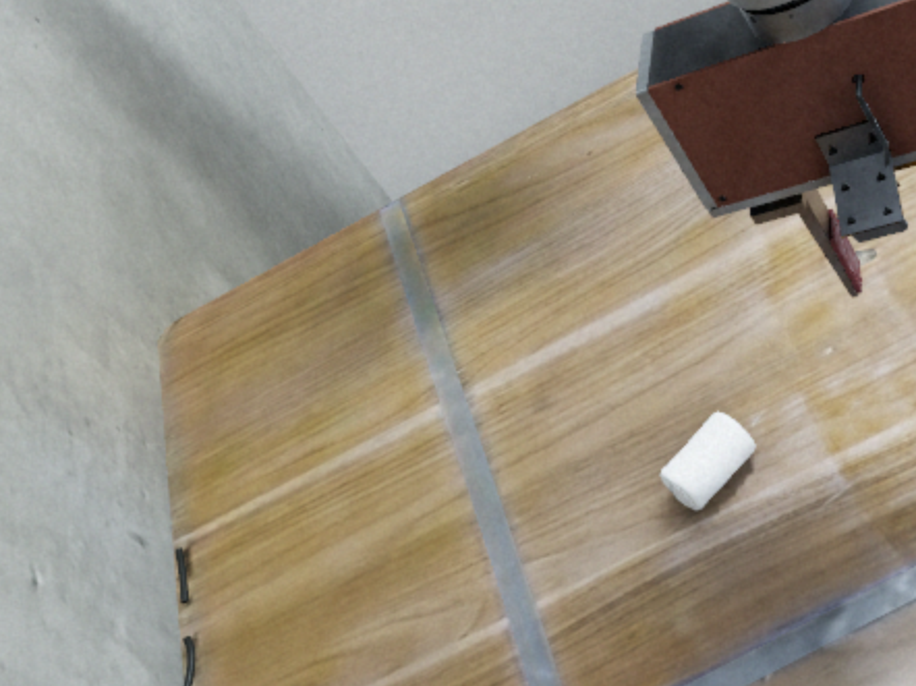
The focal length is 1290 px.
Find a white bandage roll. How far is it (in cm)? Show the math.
Location: (726, 452)
Opposite edges: (675, 497), (739, 425)
Apparent size = √((739 − 675)² + (497 − 425)²) = 96 px
Actual size ≈ 5.6 cm
Distance = focal length × actual size ÷ apparent size = 1290 × 5.6 ÷ 96 = 75.2 cm
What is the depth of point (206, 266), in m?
1.238
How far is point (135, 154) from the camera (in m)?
1.210
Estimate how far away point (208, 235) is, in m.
1.284
